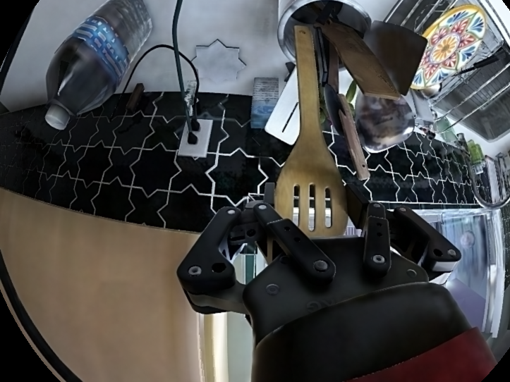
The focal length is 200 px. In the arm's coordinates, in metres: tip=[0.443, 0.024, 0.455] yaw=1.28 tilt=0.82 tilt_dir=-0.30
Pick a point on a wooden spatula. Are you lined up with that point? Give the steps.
Wooden spatula: at (346, 37)
Where the gripper would land if lowered vertically: (290, 7)
Error right in the image ≈ 0.065 m
Error up in the image ≈ 0.031 m, ignoring height (the point only appears below the landing spot because of the viewpoint)
Image right, in the arm's axes = (cos(yaw), sin(yaw)) = (cos(1.28), sin(1.28)) = (0.287, 0.958)
Image up, in the arm's axes = (-sin(yaw), cos(yaw)) = (-0.958, 0.287)
Move = error right · image right + error up · image up = 0.065 · (0.287, 0.958) + 0.031 · (-0.958, 0.287) = (-0.011, 0.071) m
Goal = tip + move = (0.443, 0.024) + (-0.011, 0.071) = (0.432, 0.095) m
Distance to move = √((-0.011)² + 0.071²) = 0.072 m
Lined up (within 0.02 m)? 0.072 ≥ 0.02, so no
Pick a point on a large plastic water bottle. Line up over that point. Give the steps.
Large plastic water bottle: at (87, 80)
Where the gripper would land if lowered vertically: (290, 7)
Error right in the image ≈ -0.319 m
Error up in the image ≈ 0.038 m, ignoring height (the point only appears below the landing spot because of the viewpoint)
Image right, in the arm's axes = (cos(yaw), sin(yaw)) = (cos(1.28), sin(1.28)) = (0.287, 0.958)
Image up, in the arm's axes = (-sin(yaw), cos(yaw)) = (-0.958, 0.287)
Move = error right · image right + error up · image up = -0.319 · (0.287, 0.958) + 0.038 · (-0.958, 0.287) = (-0.128, -0.295) m
Goal = tip + move = (0.443, 0.024) + (-0.128, -0.295) = (0.315, -0.271) m
Distance to move = √((-0.128)² + (-0.295)²) = 0.322 m
Lined up already (within 0.02 m)? 0.322 ≥ 0.02, so no
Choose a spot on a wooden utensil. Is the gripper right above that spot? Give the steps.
Wooden utensil: at (356, 148)
Where the gripper would land if lowered vertically: (290, 7)
Error right in the image ≈ 0.081 m
Error up in the image ≈ -0.060 m
Image right, in the arm's axes = (cos(yaw), sin(yaw)) = (cos(1.28), sin(1.28)) = (0.287, 0.958)
Image up, in the arm's axes = (-sin(yaw), cos(yaw)) = (-0.958, 0.287)
Move = error right · image right + error up · image up = 0.081 · (0.287, 0.958) + (-0.060) · (-0.958, 0.287) = (0.081, 0.060) m
Goal = tip + move = (0.443, 0.024) + (0.081, 0.060) = (0.524, 0.084) m
Distance to move = √(0.081² + 0.060²) = 0.101 m
Lined up (within 0.02 m)? 0.101 ≥ 0.02, so no
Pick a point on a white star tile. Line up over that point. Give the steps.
White star tile: at (226, 61)
Where the gripper would land if lowered vertically: (290, 7)
Error right in the image ≈ -0.153 m
Error up in the image ≈ -0.145 m
Image right, in the arm's axes = (cos(yaw), sin(yaw)) = (cos(1.28), sin(1.28)) = (0.287, 0.958)
Image up, in the arm's axes = (-sin(yaw), cos(yaw)) = (-0.958, 0.287)
Move = error right · image right + error up · image up = -0.153 · (0.287, 0.958) + (-0.145) · (-0.958, 0.287) = (0.095, -0.188) m
Goal = tip + move = (0.443, 0.024) + (0.095, -0.188) = (0.538, -0.164) m
Distance to move = √(0.095² + (-0.188)²) = 0.211 m
Lined up already (within 0.02 m)? 0.211 ≥ 0.02, so no
